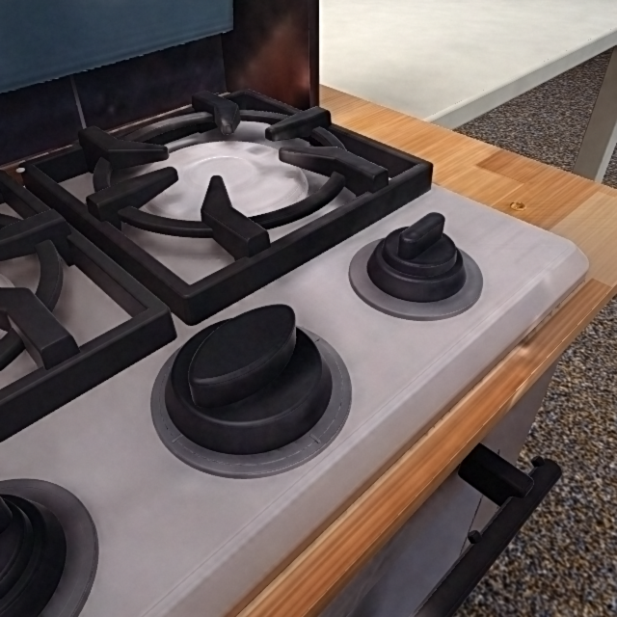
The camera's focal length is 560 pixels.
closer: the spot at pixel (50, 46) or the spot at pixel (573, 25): spot at pixel (50, 46)
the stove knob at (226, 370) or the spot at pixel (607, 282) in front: stove knob at (226, 370)
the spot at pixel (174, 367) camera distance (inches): 6
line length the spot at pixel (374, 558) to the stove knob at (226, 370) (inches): 4
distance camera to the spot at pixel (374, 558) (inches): 8
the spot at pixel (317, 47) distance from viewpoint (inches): 12
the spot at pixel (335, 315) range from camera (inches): 8
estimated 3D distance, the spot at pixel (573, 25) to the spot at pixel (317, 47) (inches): 18
